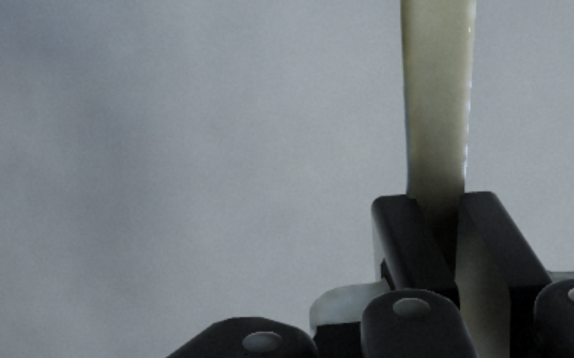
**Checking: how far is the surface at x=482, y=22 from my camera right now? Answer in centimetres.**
23.6 cm

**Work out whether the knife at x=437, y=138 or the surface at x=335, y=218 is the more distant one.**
the surface at x=335, y=218

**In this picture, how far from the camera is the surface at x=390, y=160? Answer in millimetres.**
253 mm

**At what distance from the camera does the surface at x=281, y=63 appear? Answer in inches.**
9.4 in

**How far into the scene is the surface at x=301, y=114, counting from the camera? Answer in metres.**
0.245 m

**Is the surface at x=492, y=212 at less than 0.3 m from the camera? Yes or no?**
yes

